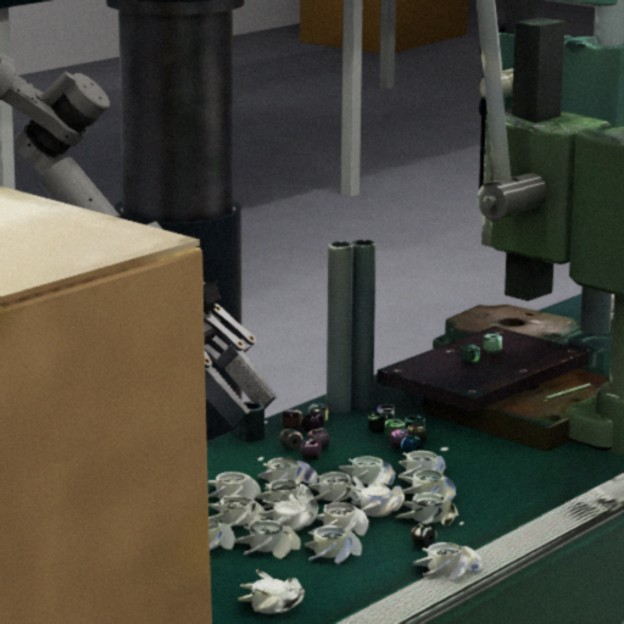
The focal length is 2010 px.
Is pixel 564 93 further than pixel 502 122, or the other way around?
pixel 564 93

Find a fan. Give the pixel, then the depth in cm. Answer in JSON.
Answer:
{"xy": [441, 560], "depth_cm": 162.3}

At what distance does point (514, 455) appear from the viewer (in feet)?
6.184

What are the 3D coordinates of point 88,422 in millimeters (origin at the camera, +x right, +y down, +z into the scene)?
(-139, 69, 1254)

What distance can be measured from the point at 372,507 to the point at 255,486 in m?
0.115

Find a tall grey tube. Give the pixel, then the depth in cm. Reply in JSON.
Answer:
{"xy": [344, 262], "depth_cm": 193.9}

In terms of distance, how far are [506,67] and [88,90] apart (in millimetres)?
440

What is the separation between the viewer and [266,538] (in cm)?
166.8

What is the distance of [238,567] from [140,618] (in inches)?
12.59

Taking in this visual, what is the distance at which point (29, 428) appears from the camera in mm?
1217

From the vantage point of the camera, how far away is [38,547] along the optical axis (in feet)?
4.078

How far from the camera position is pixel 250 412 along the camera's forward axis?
1.902 metres

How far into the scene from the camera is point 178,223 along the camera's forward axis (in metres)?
2.371

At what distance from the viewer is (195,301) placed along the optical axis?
1.307 m

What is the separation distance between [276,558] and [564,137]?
48.5 centimetres

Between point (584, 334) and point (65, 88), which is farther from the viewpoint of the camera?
point (584, 334)

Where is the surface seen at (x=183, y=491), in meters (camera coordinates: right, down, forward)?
(-0.085, 0.119, 1.336)

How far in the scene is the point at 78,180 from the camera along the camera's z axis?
1.940 meters

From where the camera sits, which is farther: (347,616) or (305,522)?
(305,522)

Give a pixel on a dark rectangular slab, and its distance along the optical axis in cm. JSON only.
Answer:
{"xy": [463, 389], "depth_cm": 194.2}
